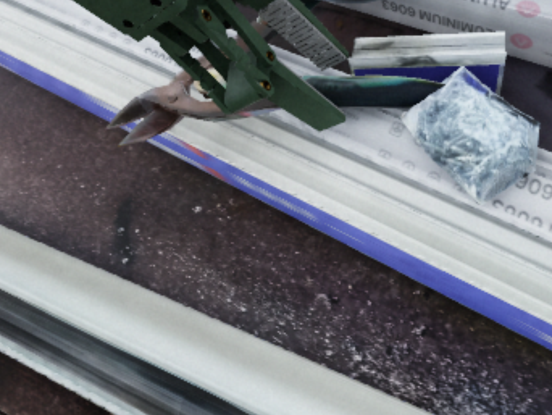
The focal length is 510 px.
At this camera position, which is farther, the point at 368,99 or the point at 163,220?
the point at 163,220

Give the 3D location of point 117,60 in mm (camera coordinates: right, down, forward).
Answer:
(-137, -129, 472)

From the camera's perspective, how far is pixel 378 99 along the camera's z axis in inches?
13.69

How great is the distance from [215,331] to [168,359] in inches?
1.61

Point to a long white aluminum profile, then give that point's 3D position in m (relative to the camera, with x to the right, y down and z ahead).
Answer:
[55,283], at (-0.174, 0.062, 0.431)

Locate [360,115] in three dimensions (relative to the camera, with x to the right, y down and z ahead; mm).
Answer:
(63, -67, 367)

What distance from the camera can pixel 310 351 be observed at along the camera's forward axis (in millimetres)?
360

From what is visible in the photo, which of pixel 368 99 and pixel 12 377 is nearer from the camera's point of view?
pixel 368 99

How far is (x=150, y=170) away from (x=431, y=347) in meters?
0.29

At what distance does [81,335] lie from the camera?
39.5 centimetres

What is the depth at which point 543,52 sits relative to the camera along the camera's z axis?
1.263 ft

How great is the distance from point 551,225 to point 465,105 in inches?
3.67

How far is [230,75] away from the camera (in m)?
0.30

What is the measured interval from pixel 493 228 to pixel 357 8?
0.875 ft

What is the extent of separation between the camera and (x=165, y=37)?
10.42 inches

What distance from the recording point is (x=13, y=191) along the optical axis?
1.676ft

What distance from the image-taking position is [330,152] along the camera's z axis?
0.37 meters
